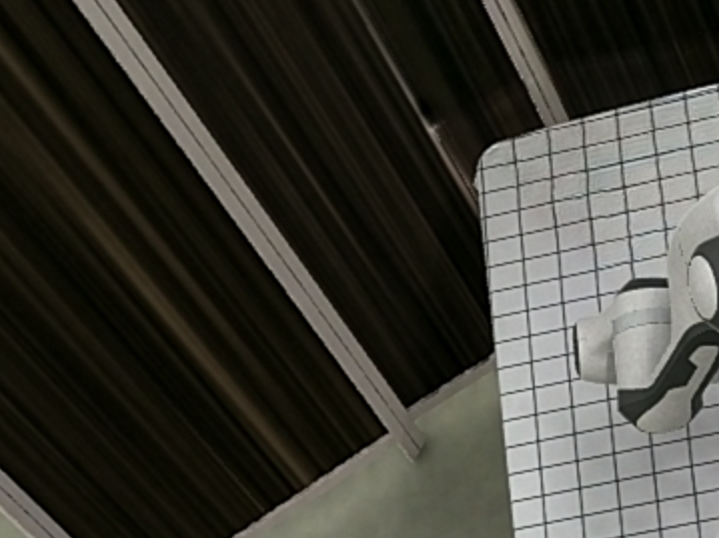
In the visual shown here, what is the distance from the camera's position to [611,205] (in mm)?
3696

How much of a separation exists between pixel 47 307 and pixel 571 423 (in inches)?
28.71

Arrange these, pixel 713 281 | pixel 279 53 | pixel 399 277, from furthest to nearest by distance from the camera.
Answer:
pixel 399 277 → pixel 279 53 → pixel 713 281

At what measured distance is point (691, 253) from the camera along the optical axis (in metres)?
3.032

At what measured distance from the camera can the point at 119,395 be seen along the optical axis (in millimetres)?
3980

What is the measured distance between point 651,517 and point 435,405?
0.980 meters

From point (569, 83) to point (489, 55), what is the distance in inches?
6.50

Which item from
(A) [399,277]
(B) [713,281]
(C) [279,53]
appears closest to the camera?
(B) [713,281]

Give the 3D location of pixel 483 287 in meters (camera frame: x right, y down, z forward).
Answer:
(0.187, 0.027, 4.241)

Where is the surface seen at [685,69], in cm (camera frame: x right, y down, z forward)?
(45.6, -28.0, 391.0)

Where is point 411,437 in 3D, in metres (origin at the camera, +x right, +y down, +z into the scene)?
(0.082, 0.265, 4.424)

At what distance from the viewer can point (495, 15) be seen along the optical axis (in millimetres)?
3772

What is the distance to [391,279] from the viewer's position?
4.120 metres

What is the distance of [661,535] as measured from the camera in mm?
3443

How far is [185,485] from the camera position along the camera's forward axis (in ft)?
13.833

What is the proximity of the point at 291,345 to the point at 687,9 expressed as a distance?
0.777 metres

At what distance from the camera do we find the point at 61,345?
12.598 ft

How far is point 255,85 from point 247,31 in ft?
0.339

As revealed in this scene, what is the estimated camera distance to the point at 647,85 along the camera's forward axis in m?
3.949

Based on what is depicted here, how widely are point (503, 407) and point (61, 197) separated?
0.628 m

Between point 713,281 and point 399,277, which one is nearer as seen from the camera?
point 713,281
